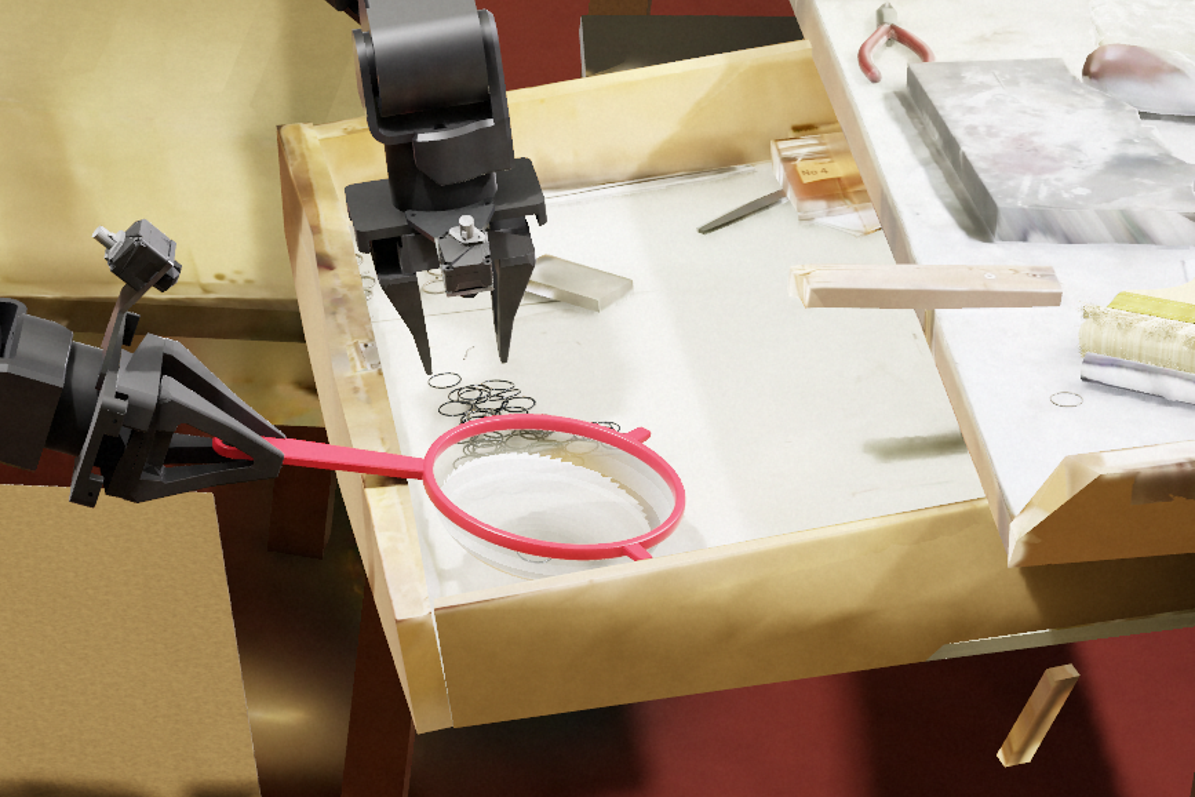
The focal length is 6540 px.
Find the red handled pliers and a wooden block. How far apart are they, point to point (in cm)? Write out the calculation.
Red handled pliers: at (917, 46), depth ≈ 370.3 cm
Wooden block: at (999, 291), depth ≈ 340.0 cm
Gap in the image plane ≈ 13.9 cm
Depth gap = 370.3 - 340.0 = 30.3 cm
Distance = √(gap in the image plane² + depth gap²) = √(13.9² + 30.3²) = 33.3 cm
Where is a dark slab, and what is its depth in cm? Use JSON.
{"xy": [1030, 137], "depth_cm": 356.1}
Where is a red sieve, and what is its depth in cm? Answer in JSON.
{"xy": [543, 505], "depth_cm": 341.7}
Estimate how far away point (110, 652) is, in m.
3.666
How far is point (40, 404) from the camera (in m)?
3.312
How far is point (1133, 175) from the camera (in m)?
3.513
